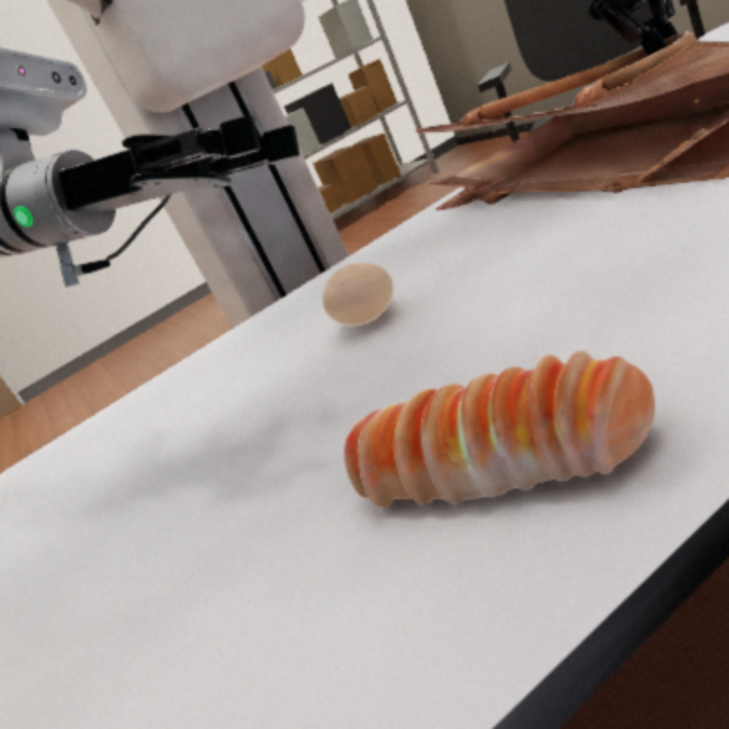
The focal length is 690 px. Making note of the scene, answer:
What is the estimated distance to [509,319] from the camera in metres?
0.493

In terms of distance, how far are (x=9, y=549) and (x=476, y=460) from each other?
1.282ft

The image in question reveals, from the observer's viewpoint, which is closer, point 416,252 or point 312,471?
point 312,471

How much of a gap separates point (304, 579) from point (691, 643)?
0.925 metres

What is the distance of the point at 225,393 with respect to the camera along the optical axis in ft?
2.003

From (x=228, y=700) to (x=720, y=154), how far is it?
567 mm

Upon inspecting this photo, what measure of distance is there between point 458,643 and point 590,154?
64.3 cm

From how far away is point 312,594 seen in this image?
321 millimetres

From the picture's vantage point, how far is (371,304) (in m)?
0.582

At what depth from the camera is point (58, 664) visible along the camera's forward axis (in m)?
0.357

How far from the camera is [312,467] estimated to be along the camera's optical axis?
0.427 meters

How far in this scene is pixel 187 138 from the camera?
0.383 m

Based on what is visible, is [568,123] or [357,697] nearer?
[357,697]

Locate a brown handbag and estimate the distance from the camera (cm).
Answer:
[699,122], 70.4 cm

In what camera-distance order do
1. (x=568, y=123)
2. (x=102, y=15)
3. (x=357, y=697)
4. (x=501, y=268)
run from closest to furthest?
1. (x=357, y=697)
2. (x=501, y=268)
3. (x=102, y=15)
4. (x=568, y=123)

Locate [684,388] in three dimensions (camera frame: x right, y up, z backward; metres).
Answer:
(0.156, -0.012, -0.339)

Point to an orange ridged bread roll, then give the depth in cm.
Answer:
(536,431), 30.1 cm

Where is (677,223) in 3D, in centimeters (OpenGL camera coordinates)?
(22.9, 10.3, -51.3)

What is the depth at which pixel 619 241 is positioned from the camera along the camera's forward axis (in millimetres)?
530
